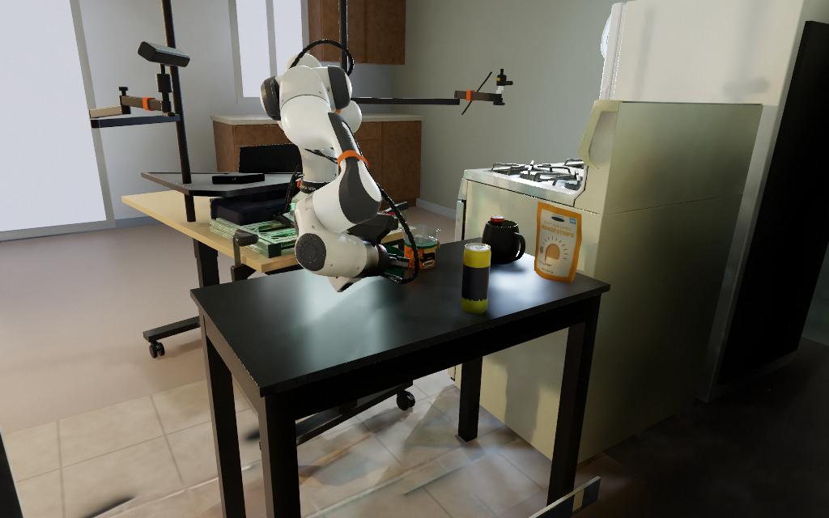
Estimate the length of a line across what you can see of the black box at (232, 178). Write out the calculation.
Actual size ≈ 17.3 cm
Opposite edges: (212, 178), (264, 178)
Apparent size = 264 − 212 = 52 px
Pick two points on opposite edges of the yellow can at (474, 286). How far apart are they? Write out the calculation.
Actual size ≈ 15.3 cm
Opposite edges: (473, 313), (478, 242)
Apparent size = √((478 − 473)² + (313 − 242)²) = 71 px
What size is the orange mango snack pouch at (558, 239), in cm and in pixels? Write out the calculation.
Actual size ≈ 18.7 cm
Opposite edges: (556, 281), (560, 208)
Apparent size = √((560 − 556)² + (281 − 208)²) = 73 px
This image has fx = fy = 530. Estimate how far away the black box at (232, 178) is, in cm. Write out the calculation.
Distance = focal length × actual size ÷ apparent size = 530 × 17.3 ÷ 52 = 176.3 cm
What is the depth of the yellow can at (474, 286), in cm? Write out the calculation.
Distance = focal length × actual size ÷ apparent size = 530 × 15.3 ÷ 71 = 114.2 cm
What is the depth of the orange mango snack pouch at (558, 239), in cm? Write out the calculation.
Distance = focal length × actual size ÷ apparent size = 530 × 18.7 ÷ 73 = 135.8 cm
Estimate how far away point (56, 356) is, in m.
2.382
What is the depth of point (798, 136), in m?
1.853
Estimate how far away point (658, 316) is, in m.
1.769
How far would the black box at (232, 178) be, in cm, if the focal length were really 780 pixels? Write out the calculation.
Distance = focal length × actual size ÷ apparent size = 780 × 17.3 ÷ 52 = 259.5 cm
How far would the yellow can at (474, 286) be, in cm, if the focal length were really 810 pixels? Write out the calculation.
Distance = focal length × actual size ÷ apparent size = 810 × 15.3 ÷ 71 = 174.5 cm
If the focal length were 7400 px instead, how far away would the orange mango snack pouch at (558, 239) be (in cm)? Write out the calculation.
Distance = focal length × actual size ÷ apparent size = 7400 × 18.7 ÷ 73 = 1895.6 cm
